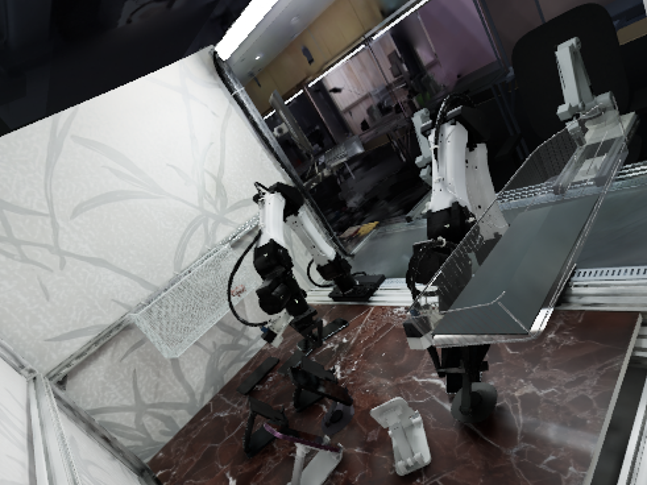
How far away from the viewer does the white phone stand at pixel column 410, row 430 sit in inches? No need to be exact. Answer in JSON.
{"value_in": 29}
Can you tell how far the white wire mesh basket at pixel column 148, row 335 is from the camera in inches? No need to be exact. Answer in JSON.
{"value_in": 50}
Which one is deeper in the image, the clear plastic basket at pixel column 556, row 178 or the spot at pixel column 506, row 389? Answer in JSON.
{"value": "spot at pixel column 506, row 389"}
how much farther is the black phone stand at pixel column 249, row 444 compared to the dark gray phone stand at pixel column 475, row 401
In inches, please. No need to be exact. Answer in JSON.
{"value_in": 12}
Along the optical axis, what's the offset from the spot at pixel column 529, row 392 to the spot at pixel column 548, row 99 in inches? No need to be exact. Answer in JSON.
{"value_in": 53}
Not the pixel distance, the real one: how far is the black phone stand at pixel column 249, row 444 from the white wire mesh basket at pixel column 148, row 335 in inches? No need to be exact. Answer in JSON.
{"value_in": 20}
